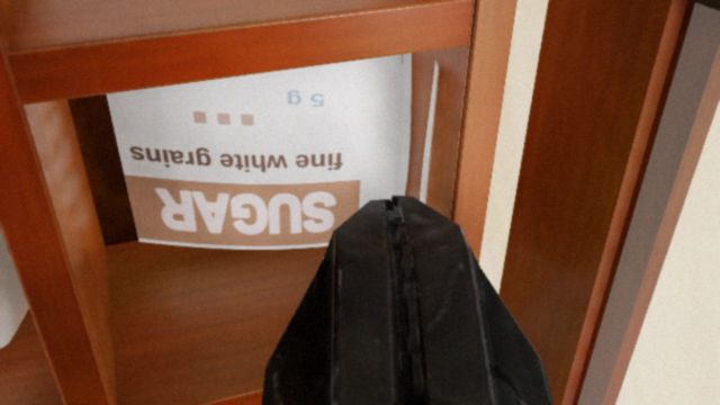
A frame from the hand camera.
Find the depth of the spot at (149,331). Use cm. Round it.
14 cm.
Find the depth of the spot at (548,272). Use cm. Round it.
11 cm.
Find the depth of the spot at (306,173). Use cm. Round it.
13 cm.
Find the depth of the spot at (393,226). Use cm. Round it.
11 cm.
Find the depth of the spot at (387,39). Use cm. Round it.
9 cm.
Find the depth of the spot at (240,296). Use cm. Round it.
14 cm.
